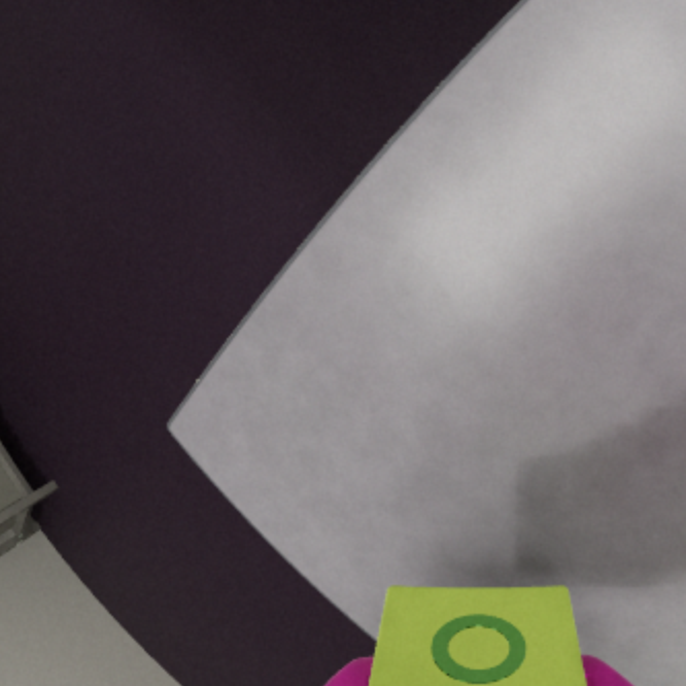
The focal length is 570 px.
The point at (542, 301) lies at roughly 3.8 inches from the camera.
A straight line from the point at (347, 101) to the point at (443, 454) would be 34.0 inches long.
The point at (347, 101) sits 34.6 inches from the camera.
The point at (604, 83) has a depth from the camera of 3.1 inches.
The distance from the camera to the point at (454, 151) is 3.8 inches.
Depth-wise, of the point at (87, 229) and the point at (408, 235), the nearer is the point at (408, 235).
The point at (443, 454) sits 4.6 inches from the camera.
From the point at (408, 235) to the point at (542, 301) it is 1.1 inches.
